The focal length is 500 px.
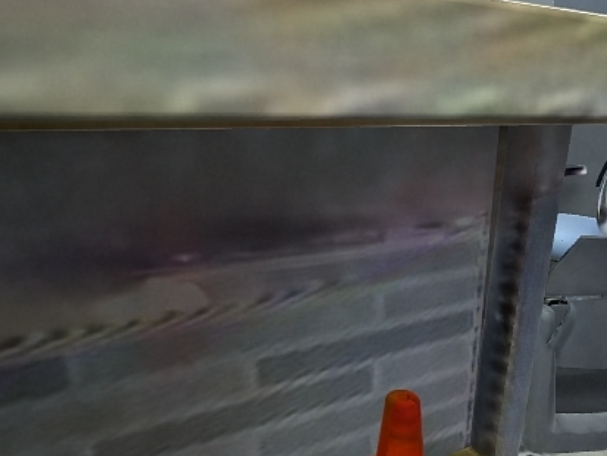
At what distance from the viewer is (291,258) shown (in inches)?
7.16

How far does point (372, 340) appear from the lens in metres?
0.206

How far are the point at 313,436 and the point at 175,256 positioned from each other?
9.7cm

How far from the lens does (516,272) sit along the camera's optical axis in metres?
0.208

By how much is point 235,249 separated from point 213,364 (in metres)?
0.042

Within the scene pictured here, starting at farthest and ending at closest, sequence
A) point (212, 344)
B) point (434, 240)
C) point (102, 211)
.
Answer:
point (434, 240) → point (212, 344) → point (102, 211)

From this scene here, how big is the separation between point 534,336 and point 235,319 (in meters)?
0.135

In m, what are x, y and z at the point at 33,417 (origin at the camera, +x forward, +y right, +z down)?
(0.158, -0.081, 0.057)

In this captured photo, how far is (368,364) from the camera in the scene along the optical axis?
0.680 ft

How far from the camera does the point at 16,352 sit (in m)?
0.152

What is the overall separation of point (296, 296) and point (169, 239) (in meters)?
0.051

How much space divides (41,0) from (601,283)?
2.841ft

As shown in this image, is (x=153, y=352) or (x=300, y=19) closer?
(x=300, y=19)

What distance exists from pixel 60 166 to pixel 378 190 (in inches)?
4.18

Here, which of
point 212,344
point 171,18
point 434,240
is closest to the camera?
point 171,18

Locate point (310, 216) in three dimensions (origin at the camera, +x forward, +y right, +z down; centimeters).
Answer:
(18.1, 0.3, -0.4)

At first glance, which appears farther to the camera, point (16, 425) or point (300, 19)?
point (16, 425)

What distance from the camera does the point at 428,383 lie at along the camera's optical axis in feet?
0.737

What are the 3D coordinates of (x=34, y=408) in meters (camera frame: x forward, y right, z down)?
(0.157, -0.081, 0.055)

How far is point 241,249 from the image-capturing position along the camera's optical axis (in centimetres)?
17.3

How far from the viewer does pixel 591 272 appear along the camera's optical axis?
0.733 meters

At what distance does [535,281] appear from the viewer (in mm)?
207

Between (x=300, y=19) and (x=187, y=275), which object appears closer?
(x=300, y=19)
